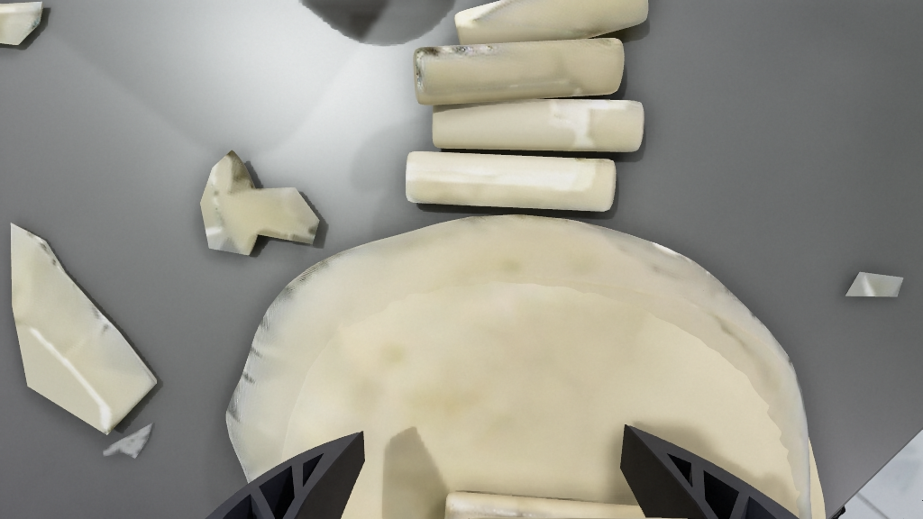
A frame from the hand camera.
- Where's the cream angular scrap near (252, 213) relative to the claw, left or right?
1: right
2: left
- 2
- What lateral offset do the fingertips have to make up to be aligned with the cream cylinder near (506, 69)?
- Right: 0.7 cm.
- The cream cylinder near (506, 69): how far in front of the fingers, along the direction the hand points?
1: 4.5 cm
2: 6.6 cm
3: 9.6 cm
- 2
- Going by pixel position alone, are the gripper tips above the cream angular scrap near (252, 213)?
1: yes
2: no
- 2
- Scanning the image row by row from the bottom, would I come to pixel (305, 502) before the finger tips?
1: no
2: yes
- 2
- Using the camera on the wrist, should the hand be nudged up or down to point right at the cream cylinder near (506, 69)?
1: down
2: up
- 2
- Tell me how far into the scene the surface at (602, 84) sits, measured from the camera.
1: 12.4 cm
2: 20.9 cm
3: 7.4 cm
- 2
